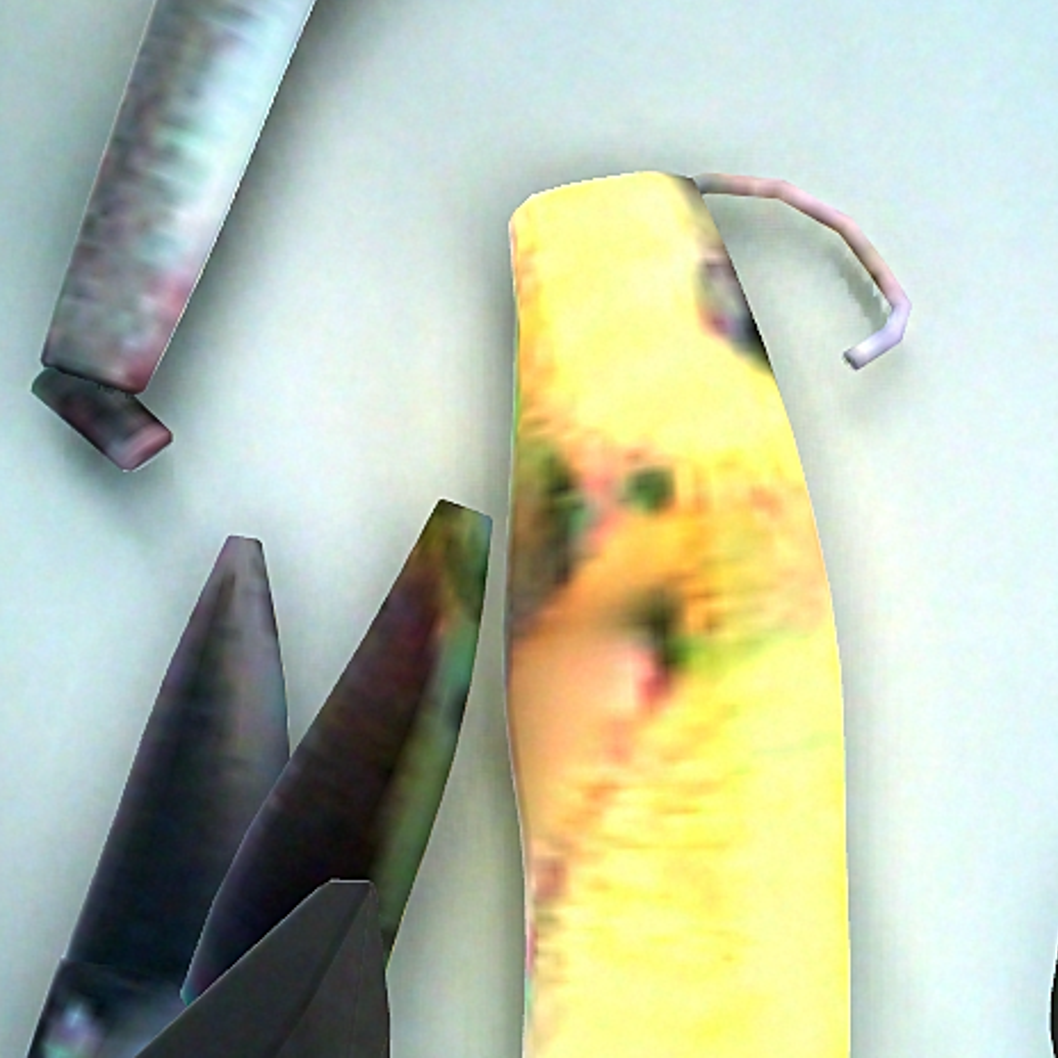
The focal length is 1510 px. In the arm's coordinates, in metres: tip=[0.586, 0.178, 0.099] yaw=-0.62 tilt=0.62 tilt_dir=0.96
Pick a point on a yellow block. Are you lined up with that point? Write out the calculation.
Yellow block: at (712, 926)
Where the gripper would land if lowered vertically: (711, 923)
Offset right in the picture ~ -0.001 m
Offset up in the picture ~ -0.001 m
Picture right, in the arm's axes = (cos(yaw), sin(yaw)) = (cos(-0.62), sin(-0.62)) = (0.814, -0.581)
Picture up, in the arm's axes = (-sin(yaw), cos(yaw)) = (0.581, 0.814)
Move = offset right * picture right + offset up * picture up = -0.001 * (0.814, -0.581) + (-0.001) * (0.581, 0.814) = (-0.001, 0.000) m
Goal = tip + move = (0.586, 0.178) + (-0.001, 0.000) = (0.585, 0.178) m
Length of the move = sqrt((-0.001)**2 + 0.000**2) = 0.001 m
Lined up (within 0.02 m)? 0.001 < 0.02, so yes
